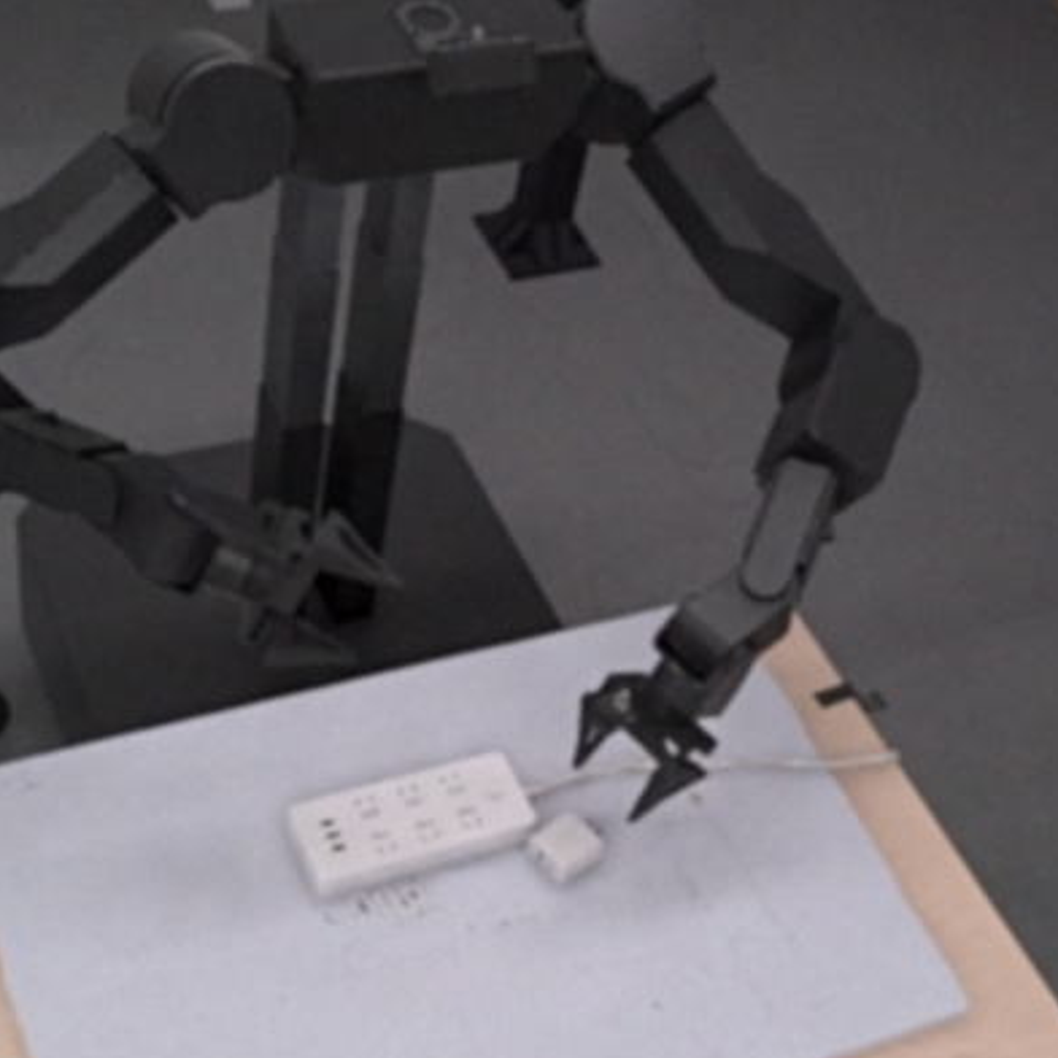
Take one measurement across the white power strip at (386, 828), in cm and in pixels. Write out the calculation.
True span ≈ 23.3 cm
Endpoints: (297, 854), (531, 788)
Apparent span = sqrt((531 - 297)^2 + (854 - 788)^2) = 243 px
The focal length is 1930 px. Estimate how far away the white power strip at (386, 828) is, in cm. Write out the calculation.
Distance = focal length * true span / apparent span = 1930 * 23.3 / 243 = 185.1 cm
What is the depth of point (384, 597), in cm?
243.7
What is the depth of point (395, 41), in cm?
165.0
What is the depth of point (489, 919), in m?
1.716
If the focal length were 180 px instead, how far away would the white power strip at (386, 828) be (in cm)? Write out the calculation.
Distance = focal length * true span / apparent span = 180 * 23.3 / 243 = 17.3 cm
